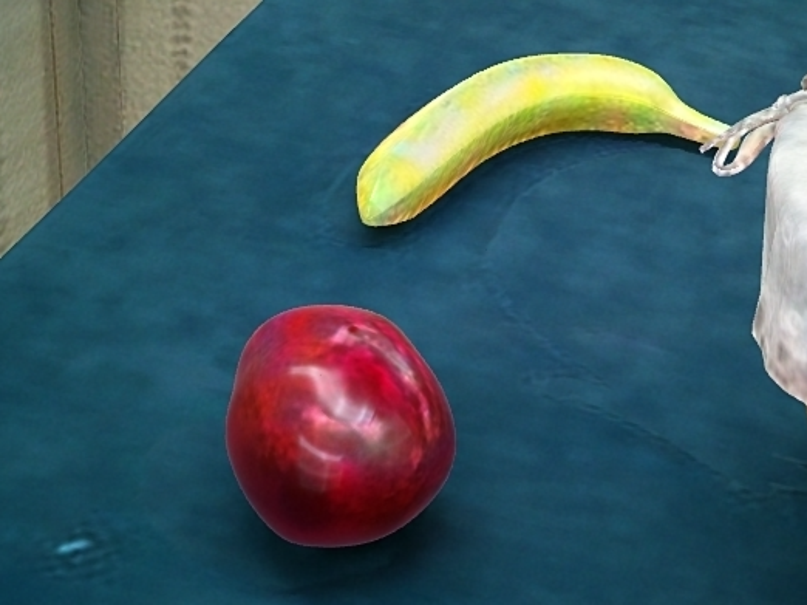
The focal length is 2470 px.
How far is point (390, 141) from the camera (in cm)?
106.3
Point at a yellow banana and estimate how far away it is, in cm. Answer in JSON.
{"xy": [640, 107], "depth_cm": 113.0}
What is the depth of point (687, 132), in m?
1.130
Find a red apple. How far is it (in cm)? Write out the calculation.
Location: (347, 446)
Edges: (279, 314), (389, 533)
Apparent span = √((389 − 279)² + (533 − 314)²) = 245 px
Physical span ≈ 8.3 cm
Depth = focal length × physical span ÷ apparent span = 2470 × 8.3 ÷ 245 = 83.7 cm
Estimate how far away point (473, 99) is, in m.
1.090
